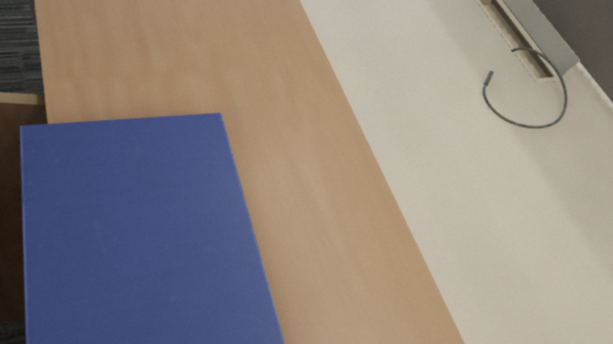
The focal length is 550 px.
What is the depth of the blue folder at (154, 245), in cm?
55.0
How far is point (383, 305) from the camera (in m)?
0.633
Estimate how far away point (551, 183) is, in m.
1.015
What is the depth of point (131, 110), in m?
0.718
